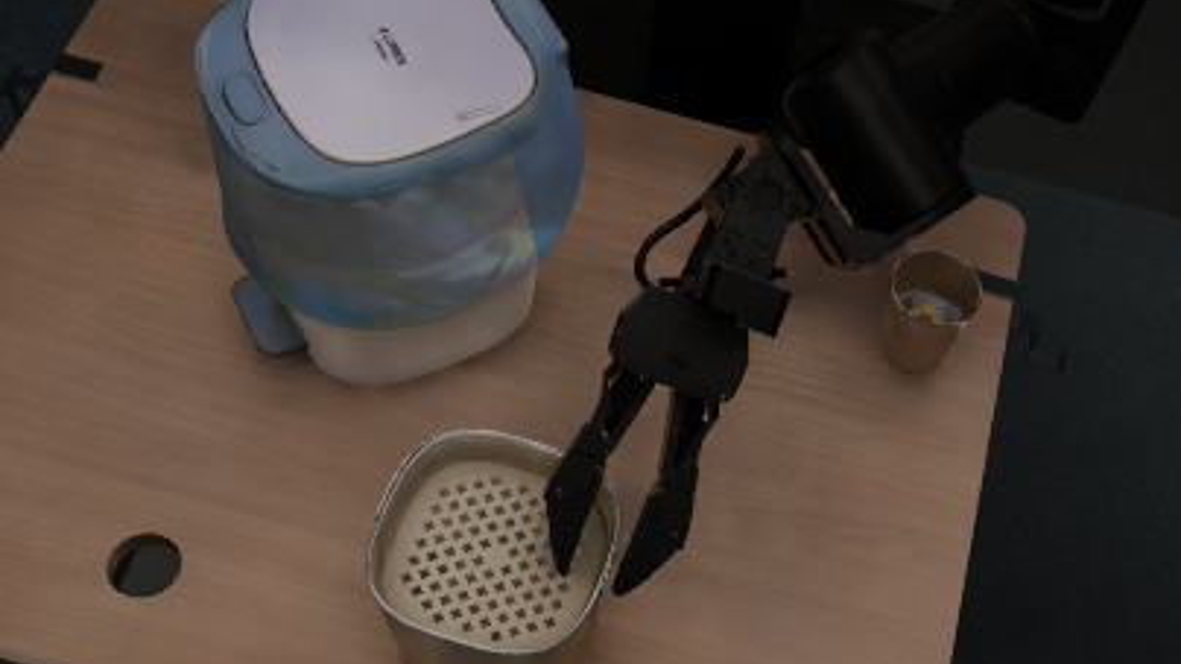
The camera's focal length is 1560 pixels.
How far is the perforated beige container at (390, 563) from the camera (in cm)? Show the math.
True span ≈ 14.3 cm
Edges: (384, 506), (604, 579)
Span in pixels = √((604 − 384)² + (579 − 506)²) = 232 px
Depth = focal length × true span / span in pixels = 1560 × 14.3 / 232 = 96.2 cm
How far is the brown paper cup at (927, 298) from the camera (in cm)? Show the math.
True span ≈ 9.7 cm
Edges: (885, 361), (956, 257)
Span in pixels = √((956 − 885)² + (361 − 257)²) = 126 px
Depth = focal length × true span / span in pixels = 1560 × 9.7 / 126 = 120.1 cm
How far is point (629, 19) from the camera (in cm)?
184.5
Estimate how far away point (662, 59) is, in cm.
165.8
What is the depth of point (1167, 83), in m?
2.35
